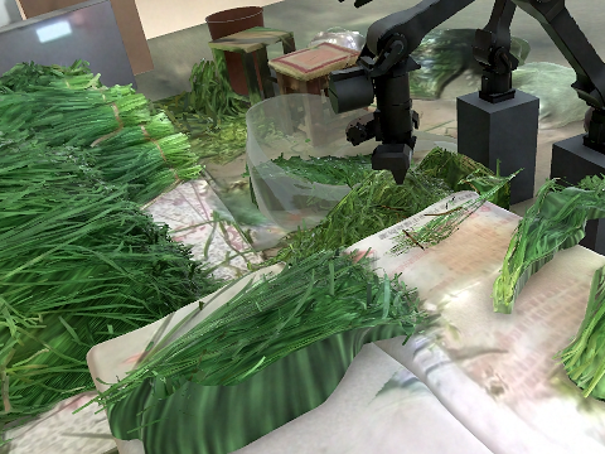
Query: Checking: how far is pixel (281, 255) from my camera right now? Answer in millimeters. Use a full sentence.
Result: From the lens, pixel (281, 255) is about 1405 millimetres away.
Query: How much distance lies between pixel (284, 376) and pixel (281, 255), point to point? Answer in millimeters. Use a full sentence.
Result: Taking depth into account, pixel (284, 376) and pixel (281, 255) are 763 millimetres apart.
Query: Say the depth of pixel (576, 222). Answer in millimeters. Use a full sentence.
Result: Pixel (576, 222) sits 870 millimetres from the camera.
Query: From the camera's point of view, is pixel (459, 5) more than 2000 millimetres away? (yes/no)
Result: No
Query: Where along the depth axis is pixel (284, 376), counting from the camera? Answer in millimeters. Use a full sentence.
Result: From where the picture was taken, pixel (284, 376) is about 649 millimetres away.
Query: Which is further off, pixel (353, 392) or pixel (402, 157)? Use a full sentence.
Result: Of pixel (353, 392) and pixel (402, 157), the one farther from the camera is pixel (402, 157).
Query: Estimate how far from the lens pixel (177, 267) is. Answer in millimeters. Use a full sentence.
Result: The camera sees pixel (177, 267) at a depth of 1244 millimetres.
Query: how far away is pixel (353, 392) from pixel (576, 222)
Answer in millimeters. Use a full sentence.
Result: The Euclidean distance from pixel (576, 222) to pixel (353, 392) measures 458 millimetres.
